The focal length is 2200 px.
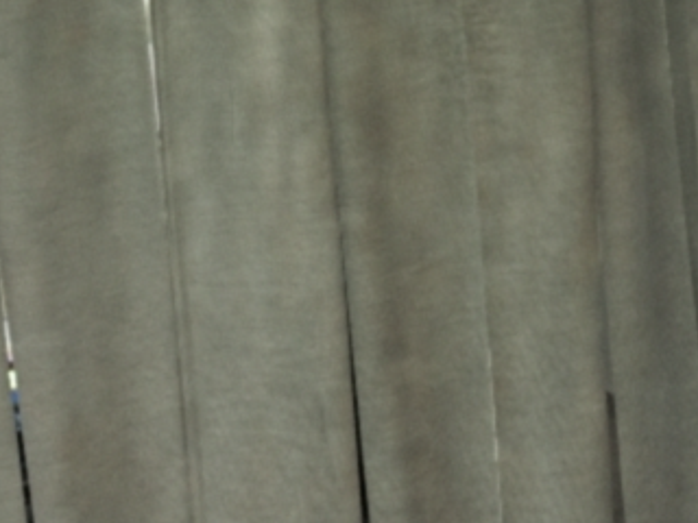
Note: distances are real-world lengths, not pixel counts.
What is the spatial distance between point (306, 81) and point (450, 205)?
21.1 centimetres

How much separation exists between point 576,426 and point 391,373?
19.9 cm

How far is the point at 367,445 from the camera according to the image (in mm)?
2100

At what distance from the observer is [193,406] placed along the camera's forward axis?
2098 millimetres

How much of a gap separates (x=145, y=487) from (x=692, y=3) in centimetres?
69.0

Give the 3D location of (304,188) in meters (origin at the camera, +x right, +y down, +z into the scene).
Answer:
(-0.041, -0.067, 2.024)

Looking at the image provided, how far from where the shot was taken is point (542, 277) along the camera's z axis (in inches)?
83.90

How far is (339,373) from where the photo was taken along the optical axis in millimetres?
2069

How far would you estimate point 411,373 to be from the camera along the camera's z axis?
212.0 centimetres

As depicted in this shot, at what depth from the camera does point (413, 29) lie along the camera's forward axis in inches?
81.51

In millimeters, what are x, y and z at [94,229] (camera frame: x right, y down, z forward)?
(-235, -29, 2031)

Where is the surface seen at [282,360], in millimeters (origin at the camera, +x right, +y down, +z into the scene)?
(-63, 93, 2070)

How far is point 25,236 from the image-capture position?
1967 millimetres

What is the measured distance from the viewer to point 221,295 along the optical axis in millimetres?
2066

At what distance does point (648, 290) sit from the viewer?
2.219 meters
